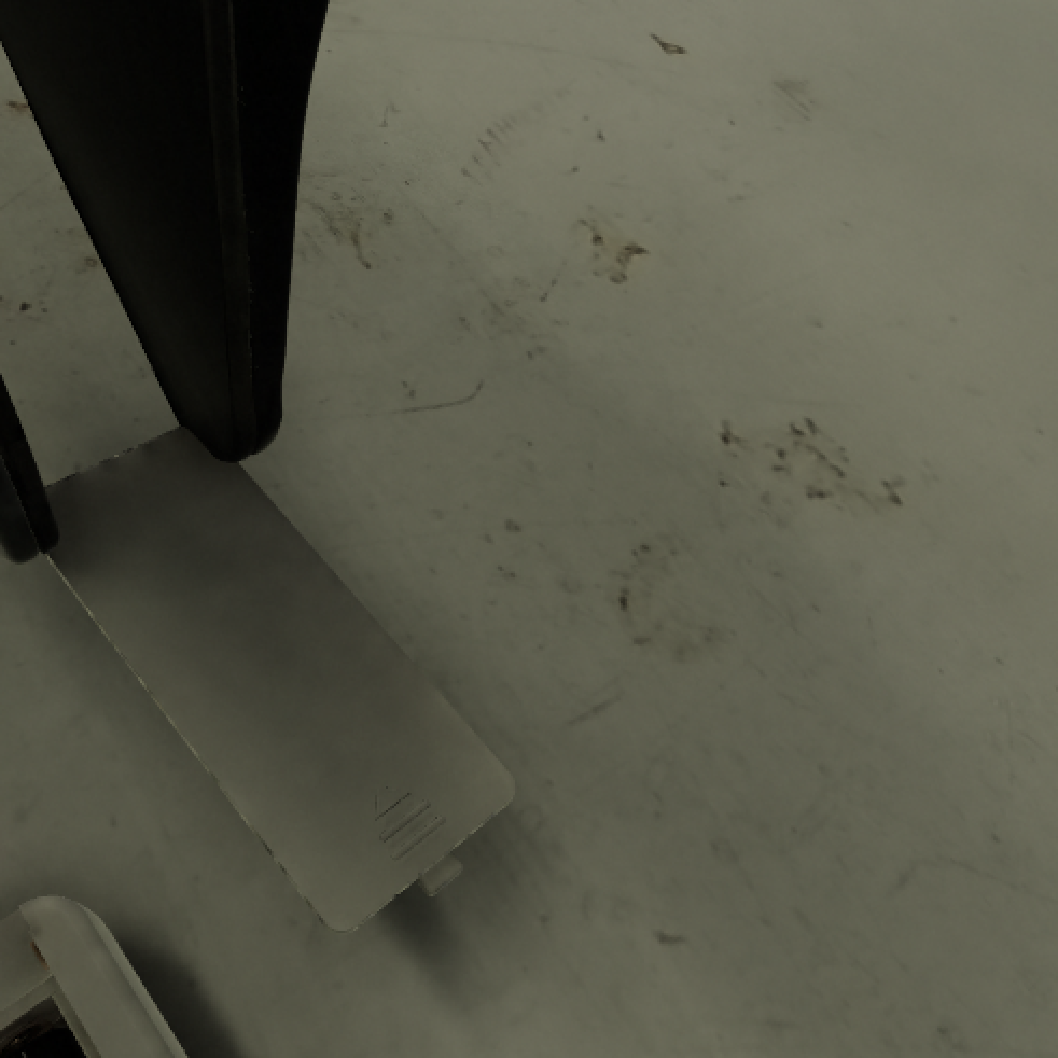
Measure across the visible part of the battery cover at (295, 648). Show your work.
Real span: about 2.4 cm
Edge pixels: (181, 735), (358, 601)
Apparent span = sqrt((358 - 181)^2 + (735 - 601)^2) = 222 px
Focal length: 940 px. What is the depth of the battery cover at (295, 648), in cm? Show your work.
Depth = focal length * real span / apparent span = 940 * 2.4 / 222 = 10.2 cm
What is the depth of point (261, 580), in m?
0.10
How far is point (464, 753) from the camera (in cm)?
9.9
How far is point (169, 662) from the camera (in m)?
0.10
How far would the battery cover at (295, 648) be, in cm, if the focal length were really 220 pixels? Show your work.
Depth = focal length * real span / apparent span = 220 * 2.4 / 222 = 2.4 cm
